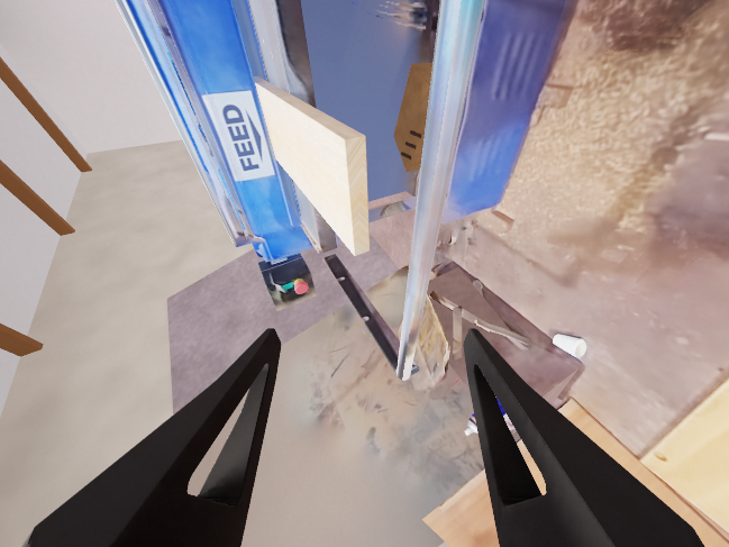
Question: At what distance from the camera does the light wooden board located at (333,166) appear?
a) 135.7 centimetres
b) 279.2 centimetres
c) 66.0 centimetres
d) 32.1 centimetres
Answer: d

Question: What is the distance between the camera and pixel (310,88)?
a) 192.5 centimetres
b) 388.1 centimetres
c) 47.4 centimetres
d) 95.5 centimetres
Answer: c

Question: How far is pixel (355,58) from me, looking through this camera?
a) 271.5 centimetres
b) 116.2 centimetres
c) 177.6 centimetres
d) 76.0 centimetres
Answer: d

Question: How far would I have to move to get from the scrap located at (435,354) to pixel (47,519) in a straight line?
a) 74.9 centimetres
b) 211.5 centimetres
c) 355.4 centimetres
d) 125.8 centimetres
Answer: d

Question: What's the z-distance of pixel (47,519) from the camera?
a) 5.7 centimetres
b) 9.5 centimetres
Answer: a

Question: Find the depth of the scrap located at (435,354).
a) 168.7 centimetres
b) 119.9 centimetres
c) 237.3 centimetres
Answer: b

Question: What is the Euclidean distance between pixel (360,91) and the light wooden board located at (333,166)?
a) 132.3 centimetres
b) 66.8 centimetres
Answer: b

